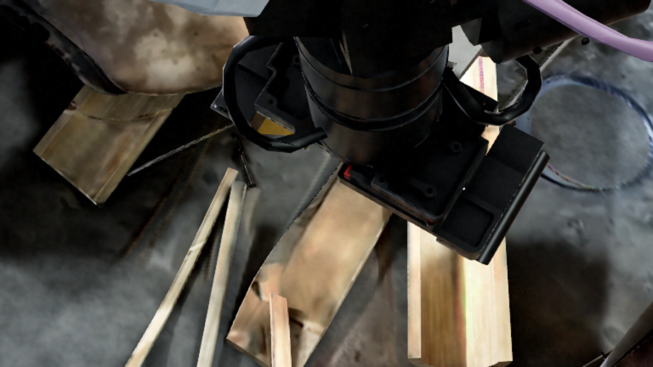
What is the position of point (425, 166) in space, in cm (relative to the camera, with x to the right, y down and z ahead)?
(4.3, -0.7, 51.5)

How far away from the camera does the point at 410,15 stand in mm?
374

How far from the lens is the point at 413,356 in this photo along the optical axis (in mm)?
677

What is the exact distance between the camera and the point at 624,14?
0.440m

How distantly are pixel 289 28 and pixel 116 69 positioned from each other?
33.7cm

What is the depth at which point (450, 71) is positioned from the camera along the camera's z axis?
18.46 inches

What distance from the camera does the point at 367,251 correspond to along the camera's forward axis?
2.380ft

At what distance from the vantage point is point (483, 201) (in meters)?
0.522

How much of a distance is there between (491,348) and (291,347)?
0.379ft

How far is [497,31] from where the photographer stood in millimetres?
430

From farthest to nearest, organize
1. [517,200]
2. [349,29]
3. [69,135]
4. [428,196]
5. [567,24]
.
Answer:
[69,135] > [517,200] > [428,196] > [349,29] > [567,24]

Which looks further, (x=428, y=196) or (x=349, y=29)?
(x=428, y=196)

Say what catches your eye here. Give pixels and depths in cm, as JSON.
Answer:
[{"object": "long thin wooden strip", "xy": [223, 275], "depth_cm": 69.8}, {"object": "bamboo strip", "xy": [283, 350], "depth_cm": 67.9}]

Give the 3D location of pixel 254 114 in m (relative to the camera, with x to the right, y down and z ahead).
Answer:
(-0.033, -0.032, 0.550)

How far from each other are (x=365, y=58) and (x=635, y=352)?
227 millimetres

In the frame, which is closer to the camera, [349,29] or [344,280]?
[349,29]

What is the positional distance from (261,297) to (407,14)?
1.161ft

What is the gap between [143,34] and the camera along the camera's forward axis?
27.82 inches
